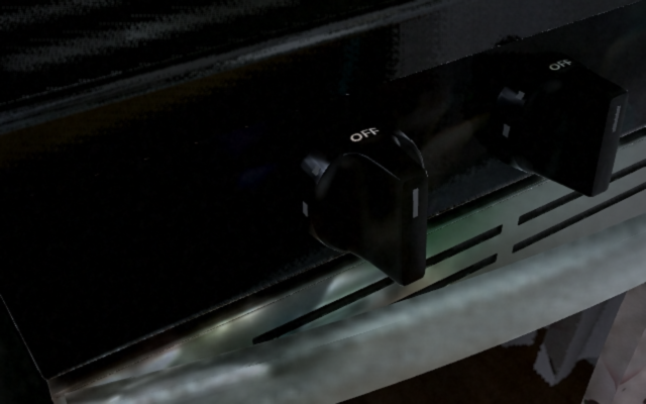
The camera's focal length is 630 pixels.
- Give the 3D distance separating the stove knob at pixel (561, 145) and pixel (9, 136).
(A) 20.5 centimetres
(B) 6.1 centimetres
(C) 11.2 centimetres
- A
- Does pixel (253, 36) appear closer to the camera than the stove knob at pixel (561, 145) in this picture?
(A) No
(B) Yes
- B
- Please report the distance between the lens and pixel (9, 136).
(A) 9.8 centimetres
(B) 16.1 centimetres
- B
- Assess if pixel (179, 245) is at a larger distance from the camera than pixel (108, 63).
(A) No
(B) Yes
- B
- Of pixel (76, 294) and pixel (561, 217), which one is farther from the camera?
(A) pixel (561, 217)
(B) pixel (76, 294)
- A
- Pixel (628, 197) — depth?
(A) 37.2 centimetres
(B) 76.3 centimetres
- A
